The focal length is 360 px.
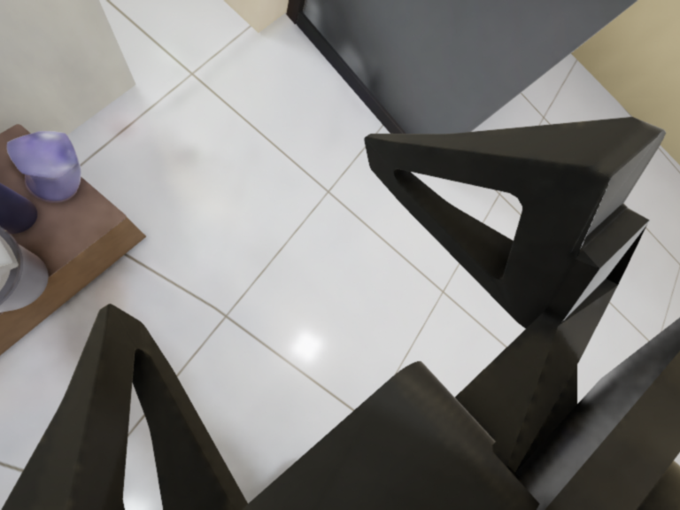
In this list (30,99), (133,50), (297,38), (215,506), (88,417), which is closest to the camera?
(88,417)

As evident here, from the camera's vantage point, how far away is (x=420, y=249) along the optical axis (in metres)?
1.173

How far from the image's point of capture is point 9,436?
2.731 feet

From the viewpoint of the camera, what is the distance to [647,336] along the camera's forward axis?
55.29 inches

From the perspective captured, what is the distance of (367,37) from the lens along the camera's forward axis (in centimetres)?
102.2

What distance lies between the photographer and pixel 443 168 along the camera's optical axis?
9.2 cm

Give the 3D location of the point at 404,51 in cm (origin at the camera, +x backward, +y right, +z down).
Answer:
(-96.0, 18.1, -55.3)

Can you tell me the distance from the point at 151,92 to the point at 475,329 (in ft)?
3.937

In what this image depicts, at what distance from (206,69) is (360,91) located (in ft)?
1.516

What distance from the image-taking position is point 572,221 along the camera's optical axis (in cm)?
6.8

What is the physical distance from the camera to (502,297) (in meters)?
0.109

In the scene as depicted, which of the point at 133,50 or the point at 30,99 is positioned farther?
the point at 133,50

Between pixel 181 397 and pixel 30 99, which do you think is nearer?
pixel 181 397

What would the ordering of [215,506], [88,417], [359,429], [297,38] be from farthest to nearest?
[297,38] → [215,506] → [88,417] → [359,429]

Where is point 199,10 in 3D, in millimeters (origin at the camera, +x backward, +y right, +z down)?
(-1108, -403, -722)

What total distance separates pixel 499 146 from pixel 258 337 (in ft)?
3.221

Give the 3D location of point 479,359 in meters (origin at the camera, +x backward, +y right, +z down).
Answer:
(-1.164, 0.478, 0.352)

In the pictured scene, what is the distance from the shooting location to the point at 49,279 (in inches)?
29.27

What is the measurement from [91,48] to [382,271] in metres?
0.879

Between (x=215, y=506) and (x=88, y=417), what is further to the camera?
(x=215, y=506)

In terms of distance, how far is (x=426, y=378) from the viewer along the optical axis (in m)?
0.049

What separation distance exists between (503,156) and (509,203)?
4.599 feet

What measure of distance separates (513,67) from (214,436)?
1130mm
